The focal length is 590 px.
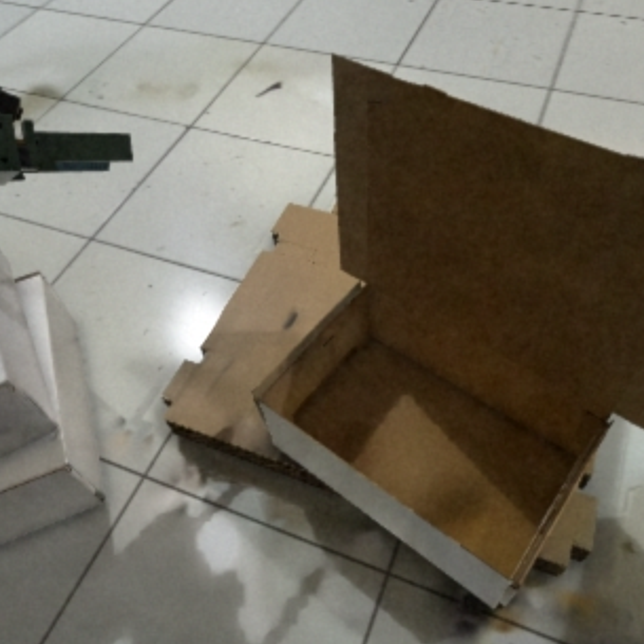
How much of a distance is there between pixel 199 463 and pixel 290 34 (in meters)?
0.983

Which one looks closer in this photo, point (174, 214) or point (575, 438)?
point (575, 438)

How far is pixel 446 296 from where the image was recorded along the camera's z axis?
23.11 inches

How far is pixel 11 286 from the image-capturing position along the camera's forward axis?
2.459 ft

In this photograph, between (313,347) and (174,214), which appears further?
(174,214)

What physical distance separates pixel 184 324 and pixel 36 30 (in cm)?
99.3

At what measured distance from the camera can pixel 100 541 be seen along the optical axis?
2.223ft

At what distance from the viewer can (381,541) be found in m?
0.642

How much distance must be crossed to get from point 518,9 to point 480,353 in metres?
1.011

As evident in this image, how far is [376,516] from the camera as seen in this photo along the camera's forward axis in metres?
0.592

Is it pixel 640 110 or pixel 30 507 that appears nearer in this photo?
pixel 30 507

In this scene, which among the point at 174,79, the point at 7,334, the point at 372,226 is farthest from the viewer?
the point at 174,79

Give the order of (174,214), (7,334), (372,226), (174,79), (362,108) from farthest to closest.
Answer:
(174,79) > (174,214) > (7,334) > (372,226) > (362,108)

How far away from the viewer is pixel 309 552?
2.113ft

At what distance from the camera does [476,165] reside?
0.459 m

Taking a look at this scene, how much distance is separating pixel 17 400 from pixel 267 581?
31.0 cm

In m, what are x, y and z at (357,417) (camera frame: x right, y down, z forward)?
(0.043, 0.109, 0.678)

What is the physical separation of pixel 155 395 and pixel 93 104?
2.337 ft

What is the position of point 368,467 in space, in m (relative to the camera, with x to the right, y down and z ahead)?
(0.052, 0.158, 0.641)

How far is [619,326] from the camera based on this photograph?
1.527 ft

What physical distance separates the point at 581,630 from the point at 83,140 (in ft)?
2.130

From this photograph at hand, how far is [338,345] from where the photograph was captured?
2.234 feet

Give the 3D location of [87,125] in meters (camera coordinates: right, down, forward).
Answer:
(-0.445, -0.377, 1.156)
